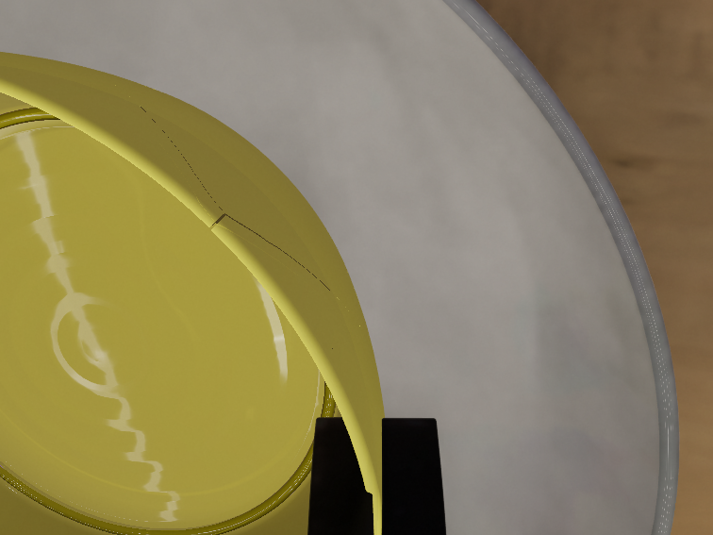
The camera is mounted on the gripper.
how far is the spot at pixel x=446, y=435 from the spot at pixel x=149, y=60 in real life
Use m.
I get 0.089 m.
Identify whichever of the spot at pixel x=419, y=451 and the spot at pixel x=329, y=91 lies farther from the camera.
That would be the spot at pixel x=329, y=91.
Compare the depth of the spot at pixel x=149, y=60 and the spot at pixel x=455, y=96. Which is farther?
The spot at pixel x=149, y=60 is further away.
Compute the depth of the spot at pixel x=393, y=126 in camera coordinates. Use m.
Close to 0.157 m.
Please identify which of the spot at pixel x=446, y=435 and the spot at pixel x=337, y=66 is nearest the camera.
The closer one is the spot at pixel x=337, y=66.
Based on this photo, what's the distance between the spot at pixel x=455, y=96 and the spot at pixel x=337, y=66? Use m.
Around 0.029 m, point to point.
